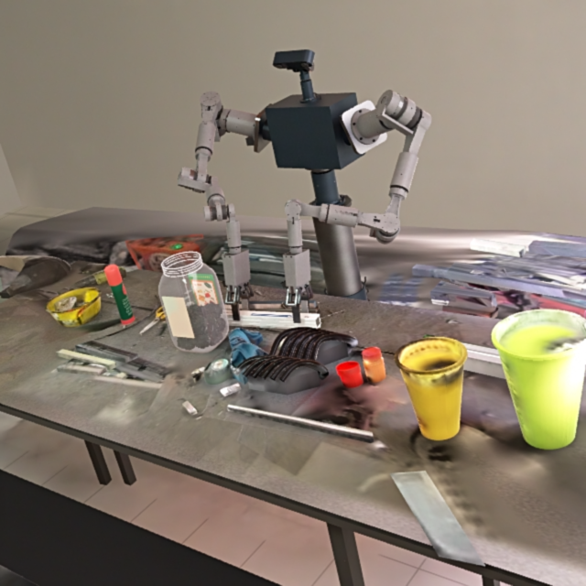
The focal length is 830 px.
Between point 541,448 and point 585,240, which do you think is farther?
point 585,240

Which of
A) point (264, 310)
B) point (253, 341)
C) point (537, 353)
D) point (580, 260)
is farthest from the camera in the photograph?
point (580, 260)

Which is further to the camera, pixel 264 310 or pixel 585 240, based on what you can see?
pixel 585 240

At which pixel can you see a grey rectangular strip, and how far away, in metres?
[437,531], 1.636 metres

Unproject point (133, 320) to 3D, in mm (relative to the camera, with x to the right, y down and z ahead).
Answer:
(-536, 91, 2796)

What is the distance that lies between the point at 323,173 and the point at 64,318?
1.029m

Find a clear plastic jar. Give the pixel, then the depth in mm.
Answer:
(191, 311), 2418 mm

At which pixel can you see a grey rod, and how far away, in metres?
(360, 436), 1.949 metres

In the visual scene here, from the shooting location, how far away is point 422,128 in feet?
8.385

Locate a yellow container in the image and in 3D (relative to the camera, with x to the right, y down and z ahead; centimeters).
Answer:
(438, 370), at (31.1, 16.6, 178.4)

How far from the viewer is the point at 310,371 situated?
2.186 meters

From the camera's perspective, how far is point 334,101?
273.3 cm

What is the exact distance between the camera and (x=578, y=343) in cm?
171.4

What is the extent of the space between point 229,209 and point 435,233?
171.0 cm

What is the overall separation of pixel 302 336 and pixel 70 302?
1005 millimetres

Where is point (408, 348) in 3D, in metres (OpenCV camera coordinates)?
(0.265, 0.127, 1.906)

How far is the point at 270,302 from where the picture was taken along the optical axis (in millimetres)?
2617

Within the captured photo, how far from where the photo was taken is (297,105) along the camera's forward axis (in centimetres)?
278.0

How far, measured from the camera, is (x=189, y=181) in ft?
8.933

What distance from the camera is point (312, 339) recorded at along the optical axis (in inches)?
89.91

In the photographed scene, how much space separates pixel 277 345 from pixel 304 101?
913 mm

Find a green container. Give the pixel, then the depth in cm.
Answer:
(546, 414), 174.0 cm
